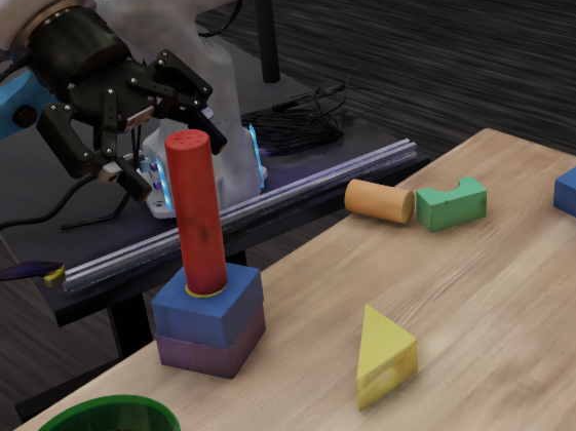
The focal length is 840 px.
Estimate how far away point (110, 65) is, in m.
0.72
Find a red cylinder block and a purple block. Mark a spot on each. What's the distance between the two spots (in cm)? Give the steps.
Red cylinder block: at (208, 247), depth ≈ 74.9 cm
Purple block: at (237, 357), depth ≈ 78.7 cm
Offset across the image ≈ 10.7 cm
Depth offset = 78.7 - 74.9 = 3.8 cm
Distance = sqrt(offset across the image^2 + depth offset^2) = sqrt(10.7^2 + 3.8^2) = 11.4 cm
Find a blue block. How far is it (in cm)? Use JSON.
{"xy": [572, 195], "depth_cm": 99.2}
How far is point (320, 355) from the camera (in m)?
0.81
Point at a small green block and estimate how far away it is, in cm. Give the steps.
Pixel: (469, 192)
Edges: (417, 213), (486, 194)
Span in pixels = sqrt((486 - 417)^2 + (213 - 194)^2) = 72 px
Physical span ≈ 8.5 cm
Distance = focal length * physical span / span in pixels = 840 * 8.5 / 72 = 99.2 cm
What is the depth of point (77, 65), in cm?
69.0
